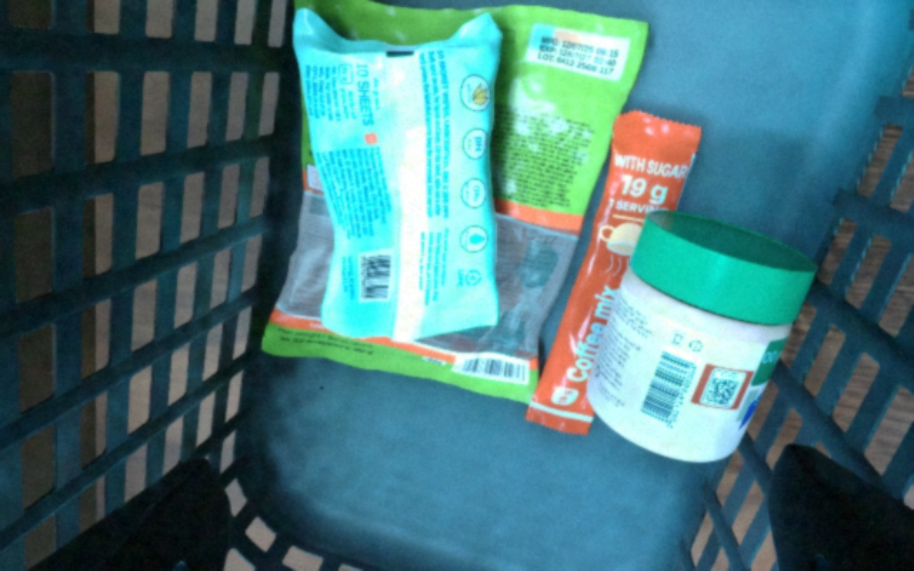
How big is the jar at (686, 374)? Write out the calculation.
True size ≈ 6.3 cm
Endpoints: (600, 344), (759, 400)
Size in pixels = sqrt((759 - 600)^2 + (400 - 344)^2) = 169 px
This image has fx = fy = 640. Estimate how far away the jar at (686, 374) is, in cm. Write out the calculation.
Depth = focal length * true size / size in pixels = 640 * 6.3 / 169 = 23.9 cm
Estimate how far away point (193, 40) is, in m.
0.208
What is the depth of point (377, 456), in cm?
34.8
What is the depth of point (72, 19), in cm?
16.2
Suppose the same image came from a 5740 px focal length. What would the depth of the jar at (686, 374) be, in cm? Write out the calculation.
Depth = focal length * true size / size in pixels = 5740 * 6.3 / 169 = 214.0 cm
